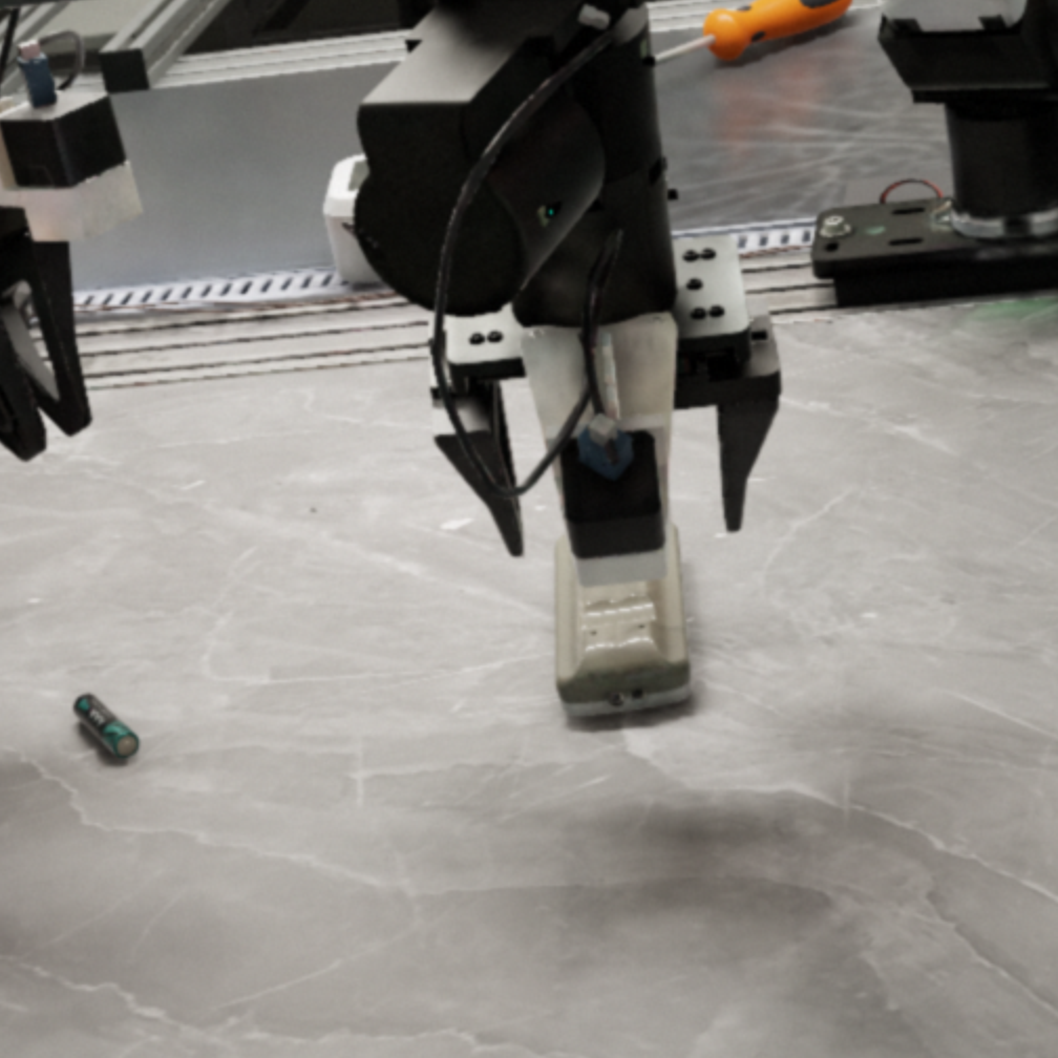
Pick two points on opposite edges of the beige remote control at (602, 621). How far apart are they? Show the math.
Real size: about 4.9 cm
Opposite edges: (554, 626), (686, 614)
Size in the image = sqrt((686 - 554)^2 + (626 - 614)^2) = 133 px
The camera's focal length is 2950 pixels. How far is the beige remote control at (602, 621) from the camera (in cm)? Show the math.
Distance from the camera = focal length * real size / size in the image = 2950 * 4.9 / 133 = 108.7 cm
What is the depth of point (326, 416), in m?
1.37
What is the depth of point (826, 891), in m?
0.94
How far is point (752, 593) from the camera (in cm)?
113.7
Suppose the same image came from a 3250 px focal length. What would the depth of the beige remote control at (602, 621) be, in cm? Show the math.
Distance from the camera = focal length * real size / size in the image = 3250 * 4.9 / 133 = 119.7 cm
